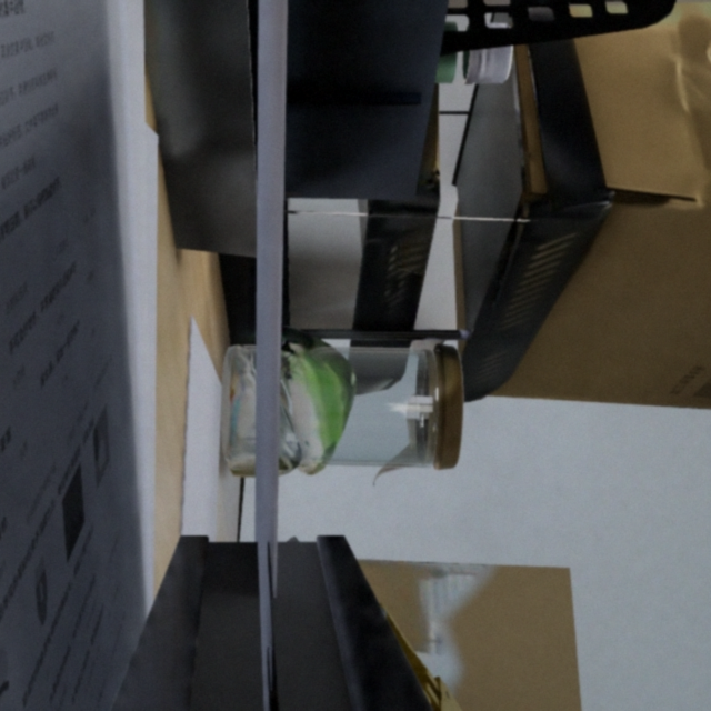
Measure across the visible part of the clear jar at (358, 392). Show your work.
True span ≈ 9.8 cm
Endpoints: (357, 466), (359, 346)
Span in the image = √((359 − 357)² + (466 − 346)²) = 120 px
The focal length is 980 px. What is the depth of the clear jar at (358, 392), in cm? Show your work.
Depth = focal length × true span / span in the image = 980 × 9.8 / 120 = 80.0 cm
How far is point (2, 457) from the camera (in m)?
0.199
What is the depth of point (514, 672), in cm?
197.9
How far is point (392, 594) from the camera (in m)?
2.060
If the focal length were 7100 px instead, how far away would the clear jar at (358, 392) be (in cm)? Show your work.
Depth = focal length × true span / span in the image = 7100 × 9.8 / 120 = 579.8 cm
